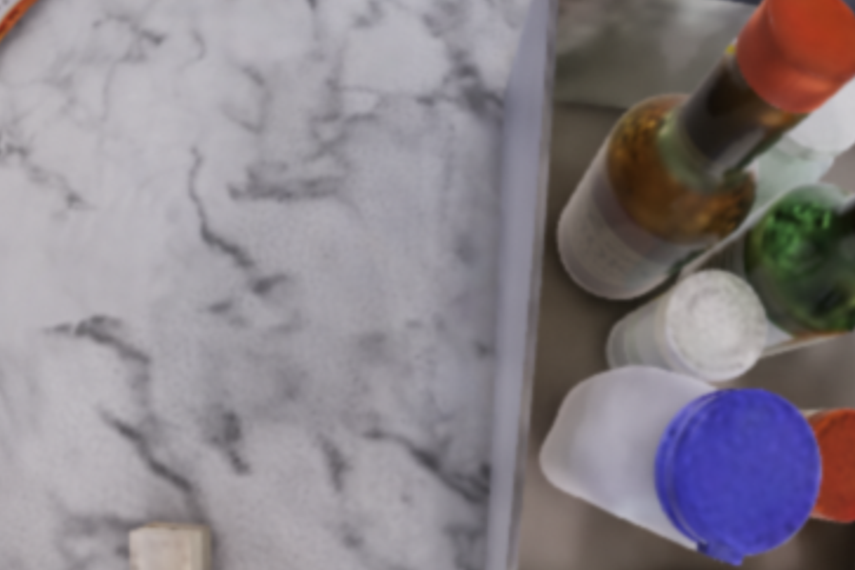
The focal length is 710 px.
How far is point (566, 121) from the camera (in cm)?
30.0
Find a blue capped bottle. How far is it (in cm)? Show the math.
Position in the image: (594, 446)
Endpoints: (612, 513), (676, 372)
Span in the image = √((676 − 612)² + (513 − 372)²) = 155 px
True span ≈ 4.2 cm
Distance = focal length × true span ÷ span in the image = 710 × 4.2 ÷ 155 = 19.2 cm
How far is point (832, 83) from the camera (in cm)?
12.1
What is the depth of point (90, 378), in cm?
28.6
